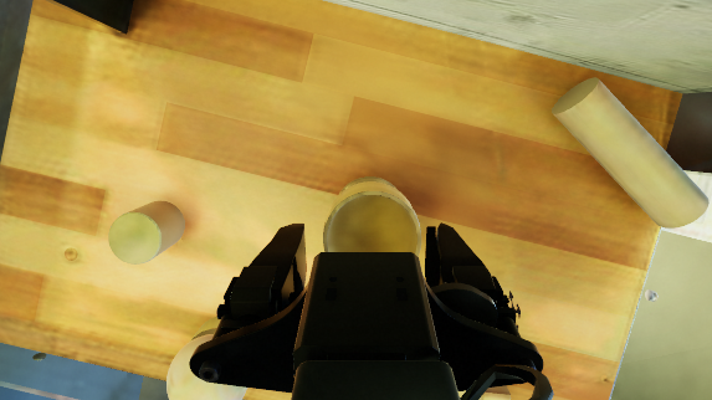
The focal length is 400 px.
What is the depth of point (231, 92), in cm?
23.9
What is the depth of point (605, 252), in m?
0.25
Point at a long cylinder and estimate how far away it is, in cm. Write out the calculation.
Pixel: (670, 200)
Edge pixels: (570, 90), (692, 222)
Size in the image = sqrt((692 - 570)^2 + (222 - 90)^2) = 180 px
Physical size: about 9.4 cm
Distance from the camera = focal length * physical size / size in the image = 400 * 9.4 / 180 = 20.9 cm
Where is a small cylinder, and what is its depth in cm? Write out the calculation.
Pixel: (129, 241)
Edge pixels: (135, 208), (157, 254)
Size in the image = sqrt((157 - 135)^2 + (254 - 208)^2) = 51 px
Physical size: about 2.7 cm
Distance from the camera = focal length * physical size / size in the image = 400 * 2.7 / 51 = 21.2 cm
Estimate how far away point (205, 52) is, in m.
0.24
